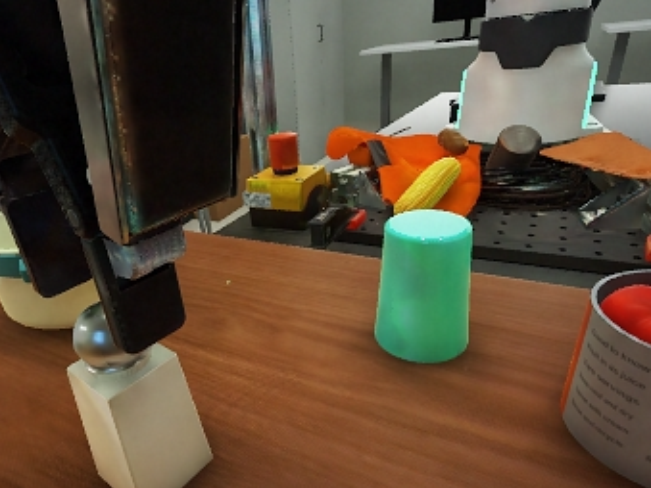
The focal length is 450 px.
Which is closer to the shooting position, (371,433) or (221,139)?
(221,139)

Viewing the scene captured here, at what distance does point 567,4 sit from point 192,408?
59.2cm

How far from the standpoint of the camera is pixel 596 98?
111.9 cm

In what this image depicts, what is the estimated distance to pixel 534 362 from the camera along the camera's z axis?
9.06 inches

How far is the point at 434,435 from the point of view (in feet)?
0.620

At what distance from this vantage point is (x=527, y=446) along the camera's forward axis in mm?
184

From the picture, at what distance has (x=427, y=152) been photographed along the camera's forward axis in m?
0.588

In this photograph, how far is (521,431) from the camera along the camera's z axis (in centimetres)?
19.1

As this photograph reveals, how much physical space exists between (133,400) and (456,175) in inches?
16.57

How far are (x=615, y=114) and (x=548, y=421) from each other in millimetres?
972

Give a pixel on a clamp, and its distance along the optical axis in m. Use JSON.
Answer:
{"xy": [337, 218], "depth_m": 0.455}

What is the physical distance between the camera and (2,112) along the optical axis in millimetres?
89

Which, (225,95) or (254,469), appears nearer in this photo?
(225,95)

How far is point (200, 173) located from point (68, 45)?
0.032 m

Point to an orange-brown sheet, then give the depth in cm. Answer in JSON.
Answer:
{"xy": [602, 158], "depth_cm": 50.2}

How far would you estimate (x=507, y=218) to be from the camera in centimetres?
48.9

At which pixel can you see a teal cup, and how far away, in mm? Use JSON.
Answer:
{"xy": [425, 246], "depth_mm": 208}

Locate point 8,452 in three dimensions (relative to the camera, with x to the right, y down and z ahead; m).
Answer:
(-0.143, 0.095, 0.179)

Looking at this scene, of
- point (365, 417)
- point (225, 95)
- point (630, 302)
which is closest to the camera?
point (225, 95)

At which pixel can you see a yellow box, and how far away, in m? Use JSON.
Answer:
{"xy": [285, 206], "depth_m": 0.515}

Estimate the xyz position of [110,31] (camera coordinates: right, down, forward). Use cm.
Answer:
(-3.2, -3.1, 6.6)
